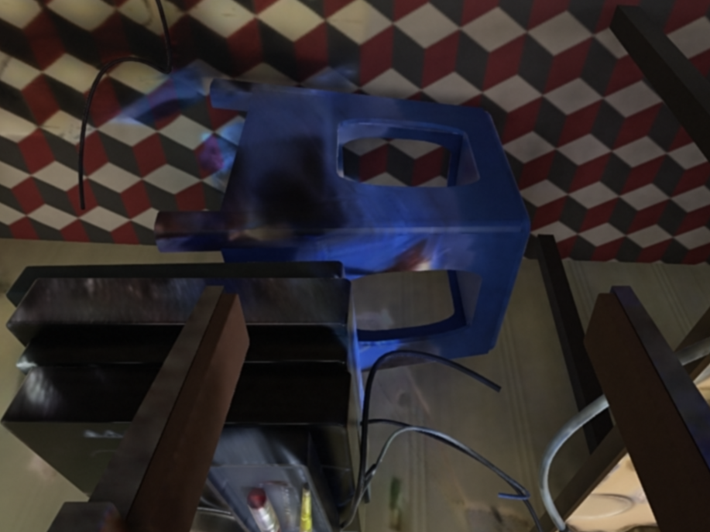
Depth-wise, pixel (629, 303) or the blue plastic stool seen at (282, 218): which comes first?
Pixel (629, 303).
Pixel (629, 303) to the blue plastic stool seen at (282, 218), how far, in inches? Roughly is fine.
About 21 in.
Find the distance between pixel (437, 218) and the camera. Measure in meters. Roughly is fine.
About 0.61 m.
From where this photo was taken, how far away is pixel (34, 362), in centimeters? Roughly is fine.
About 50 cm.
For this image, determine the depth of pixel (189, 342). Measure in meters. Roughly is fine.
About 0.09 m.
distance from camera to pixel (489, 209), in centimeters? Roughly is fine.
About 63 cm.
